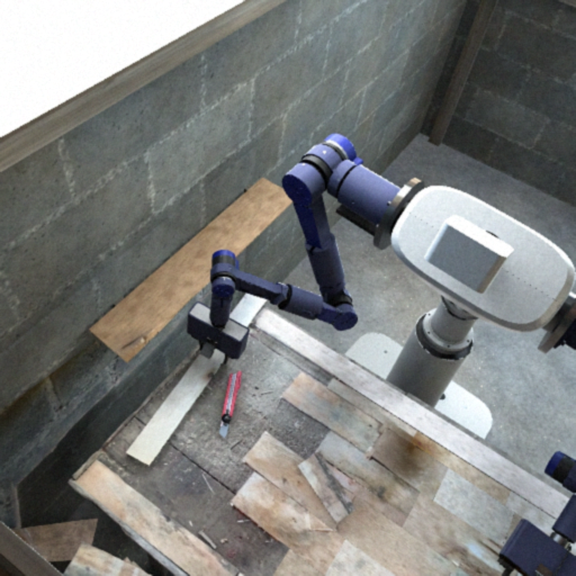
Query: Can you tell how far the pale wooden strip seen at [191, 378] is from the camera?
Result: 1.46 m.
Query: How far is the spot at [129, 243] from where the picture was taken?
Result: 1.41 m.
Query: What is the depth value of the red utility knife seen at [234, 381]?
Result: 1.49 m.
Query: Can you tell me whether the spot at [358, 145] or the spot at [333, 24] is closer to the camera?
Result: The spot at [333, 24].
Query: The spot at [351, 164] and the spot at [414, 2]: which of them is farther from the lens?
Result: The spot at [414, 2].
